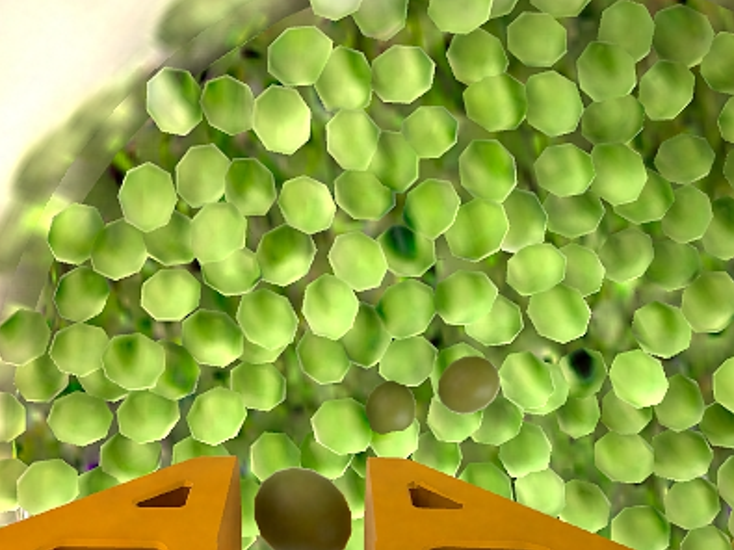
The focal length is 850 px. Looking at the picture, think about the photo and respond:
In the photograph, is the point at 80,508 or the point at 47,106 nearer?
the point at 80,508

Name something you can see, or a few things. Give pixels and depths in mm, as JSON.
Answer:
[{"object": "dark olive pea", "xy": [292, 515], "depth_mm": 89}]

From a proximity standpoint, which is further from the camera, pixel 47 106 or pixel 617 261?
pixel 617 261

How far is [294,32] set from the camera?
145mm

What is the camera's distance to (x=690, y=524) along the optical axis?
0.538 feet

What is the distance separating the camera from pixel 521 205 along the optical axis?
0.15 metres

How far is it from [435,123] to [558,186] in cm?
2.5

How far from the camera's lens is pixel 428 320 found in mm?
151

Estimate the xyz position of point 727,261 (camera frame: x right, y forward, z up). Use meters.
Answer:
(0.068, 0.165, 0.003)

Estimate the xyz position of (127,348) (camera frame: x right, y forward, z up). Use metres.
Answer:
(-0.041, 0.143, -0.013)

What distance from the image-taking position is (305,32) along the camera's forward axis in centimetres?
14.5

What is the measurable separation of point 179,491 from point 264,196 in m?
0.07

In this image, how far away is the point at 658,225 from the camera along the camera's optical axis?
164 millimetres

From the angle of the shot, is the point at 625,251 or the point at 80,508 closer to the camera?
the point at 80,508

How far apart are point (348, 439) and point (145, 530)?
78 mm

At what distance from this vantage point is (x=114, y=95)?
152 millimetres

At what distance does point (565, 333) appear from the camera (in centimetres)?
15.3
